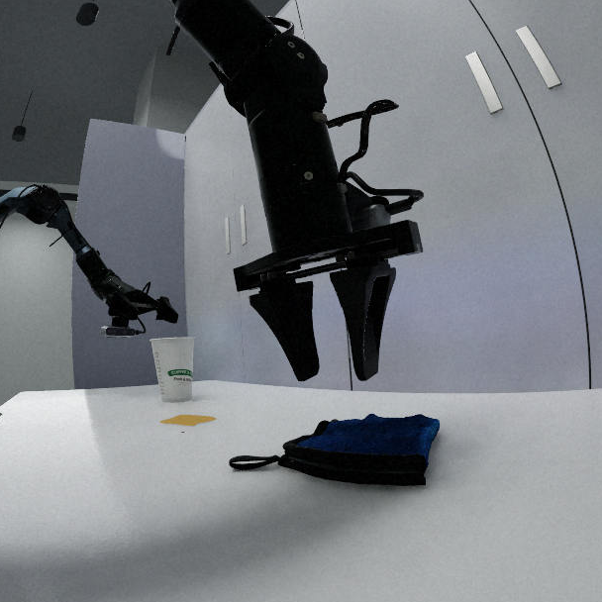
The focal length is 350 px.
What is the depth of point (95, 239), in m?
1.179
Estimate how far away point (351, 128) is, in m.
0.621
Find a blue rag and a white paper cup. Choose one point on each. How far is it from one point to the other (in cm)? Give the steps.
Blue rag: pixel (402, 444), depth ≈ 20.4 cm
White paper cup: pixel (176, 366), depth ≈ 60.4 cm
Gap in the image plane ≈ 25.5 cm
Depth gap = 60.4 − 20.4 = 40.0 cm
Straight-line distance = √(gap in the image plane² + depth gap²) = √(25.5² + 40.0²) = 47.4 cm
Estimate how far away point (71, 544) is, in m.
0.116
